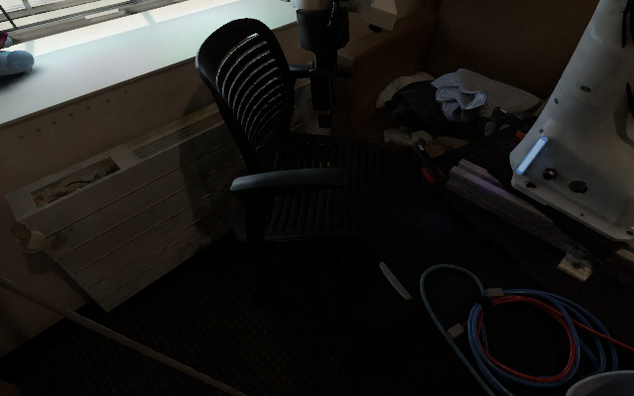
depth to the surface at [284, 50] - 1213 millimeters
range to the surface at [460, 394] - 1003 millimeters
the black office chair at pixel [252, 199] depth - 712 millimeters
